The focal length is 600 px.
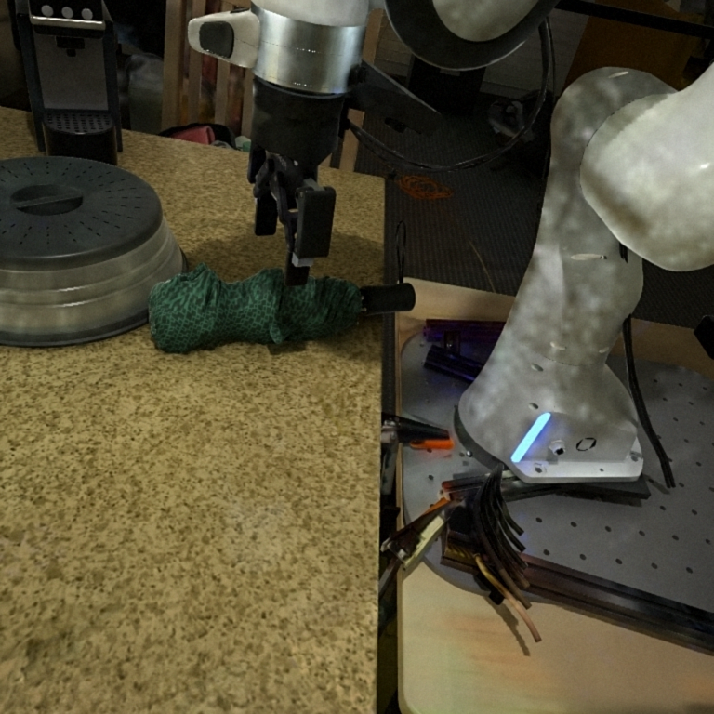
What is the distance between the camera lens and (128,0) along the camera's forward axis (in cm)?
199.5

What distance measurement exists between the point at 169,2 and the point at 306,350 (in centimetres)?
103.6

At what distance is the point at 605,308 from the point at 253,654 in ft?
1.38

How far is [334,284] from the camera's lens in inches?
24.73

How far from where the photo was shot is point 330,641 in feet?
1.29

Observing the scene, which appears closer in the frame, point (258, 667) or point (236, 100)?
point (258, 667)

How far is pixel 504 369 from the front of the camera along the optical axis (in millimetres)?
650

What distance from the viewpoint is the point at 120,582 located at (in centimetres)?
40.0

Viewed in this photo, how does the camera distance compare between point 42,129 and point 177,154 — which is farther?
point 177,154

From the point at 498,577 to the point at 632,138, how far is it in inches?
15.75

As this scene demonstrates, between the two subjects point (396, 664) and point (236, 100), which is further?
point (236, 100)

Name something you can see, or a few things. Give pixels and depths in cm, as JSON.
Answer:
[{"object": "wooden chair", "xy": [176, 71], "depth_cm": 131.9}]

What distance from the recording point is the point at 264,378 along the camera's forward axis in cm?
57.4

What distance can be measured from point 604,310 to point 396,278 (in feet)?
6.14

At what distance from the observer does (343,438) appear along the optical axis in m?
0.53

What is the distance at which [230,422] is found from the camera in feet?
1.72

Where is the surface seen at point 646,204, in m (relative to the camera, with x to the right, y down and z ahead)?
(0.211, -0.111, 0.437)

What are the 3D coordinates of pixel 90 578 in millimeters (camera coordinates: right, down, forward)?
(-176, 147, 398)
